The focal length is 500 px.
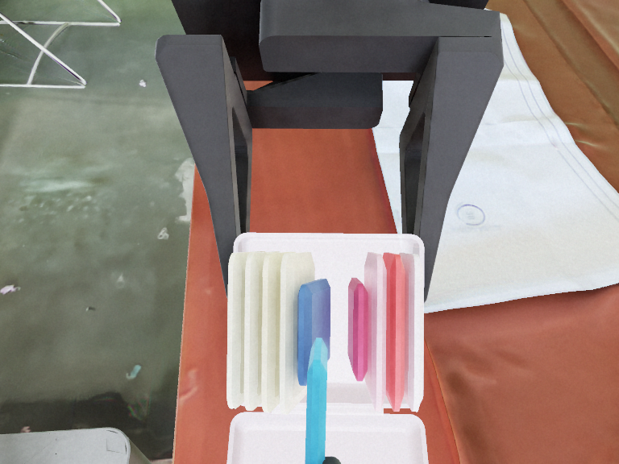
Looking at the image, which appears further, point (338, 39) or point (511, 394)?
point (511, 394)

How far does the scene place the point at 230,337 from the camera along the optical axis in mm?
132

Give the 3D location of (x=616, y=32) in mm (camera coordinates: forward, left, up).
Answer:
(634, -393, 255)

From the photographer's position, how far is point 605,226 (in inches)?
16.96

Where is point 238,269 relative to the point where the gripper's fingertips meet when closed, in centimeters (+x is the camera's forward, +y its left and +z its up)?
(3.1, 2.0, 4.2)

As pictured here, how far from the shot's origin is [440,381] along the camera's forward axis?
340 mm

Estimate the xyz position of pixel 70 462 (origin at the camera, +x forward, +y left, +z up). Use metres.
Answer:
(0.878, 0.423, -0.409)

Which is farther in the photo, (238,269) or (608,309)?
(608,309)

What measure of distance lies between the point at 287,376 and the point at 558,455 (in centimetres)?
27.1

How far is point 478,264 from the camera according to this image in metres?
0.399

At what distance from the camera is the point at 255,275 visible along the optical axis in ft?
0.433

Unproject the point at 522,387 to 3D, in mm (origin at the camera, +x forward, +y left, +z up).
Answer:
(344, -148, -108)

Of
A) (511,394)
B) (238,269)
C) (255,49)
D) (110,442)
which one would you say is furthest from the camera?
(110,442)

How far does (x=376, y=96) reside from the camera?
187mm

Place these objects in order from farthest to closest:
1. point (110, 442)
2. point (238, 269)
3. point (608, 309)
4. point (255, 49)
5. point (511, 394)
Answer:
1. point (110, 442)
2. point (608, 309)
3. point (511, 394)
4. point (255, 49)
5. point (238, 269)

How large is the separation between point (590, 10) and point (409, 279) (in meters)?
0.712

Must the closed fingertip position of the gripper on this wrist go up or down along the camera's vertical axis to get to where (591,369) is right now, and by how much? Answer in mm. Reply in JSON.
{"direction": "down", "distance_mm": 45}

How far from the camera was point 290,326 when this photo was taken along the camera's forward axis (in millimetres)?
129

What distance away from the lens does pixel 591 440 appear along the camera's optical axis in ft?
1.056

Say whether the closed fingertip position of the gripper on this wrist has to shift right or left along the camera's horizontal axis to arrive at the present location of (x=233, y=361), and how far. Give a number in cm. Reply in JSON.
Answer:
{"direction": "left", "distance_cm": 2.1}

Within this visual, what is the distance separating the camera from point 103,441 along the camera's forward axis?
0.901 meters

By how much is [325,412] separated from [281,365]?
33mm

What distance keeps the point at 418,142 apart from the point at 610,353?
0.913 ft

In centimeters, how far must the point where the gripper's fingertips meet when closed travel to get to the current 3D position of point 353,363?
3.7

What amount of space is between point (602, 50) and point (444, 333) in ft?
1.512

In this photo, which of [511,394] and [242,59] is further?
[511,394]

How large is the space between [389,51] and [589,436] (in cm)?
30.1
